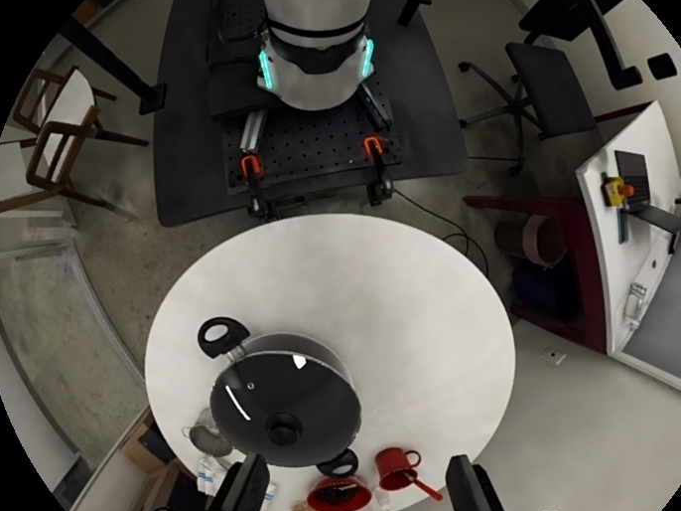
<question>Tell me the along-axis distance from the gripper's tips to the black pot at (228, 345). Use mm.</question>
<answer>219 millimetres</answer>
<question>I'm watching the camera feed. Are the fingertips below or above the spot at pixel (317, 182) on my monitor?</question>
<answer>below</answer>
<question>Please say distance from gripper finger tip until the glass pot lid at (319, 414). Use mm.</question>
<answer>278 millimetres</answer>
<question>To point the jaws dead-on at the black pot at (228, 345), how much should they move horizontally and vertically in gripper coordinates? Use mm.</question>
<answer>189 millimetres to the left; 56 millimetres down</answer>
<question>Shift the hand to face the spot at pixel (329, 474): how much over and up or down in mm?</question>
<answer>62 millimetres to the left; 345 millimetres down</answer>
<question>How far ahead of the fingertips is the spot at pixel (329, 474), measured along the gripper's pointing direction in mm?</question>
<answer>234 millimetres</answer>
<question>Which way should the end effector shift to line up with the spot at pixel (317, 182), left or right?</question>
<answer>left</answer>
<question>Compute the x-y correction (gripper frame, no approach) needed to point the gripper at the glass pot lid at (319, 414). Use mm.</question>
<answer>63 millimetres to the left; 163 millimetres down</answer>
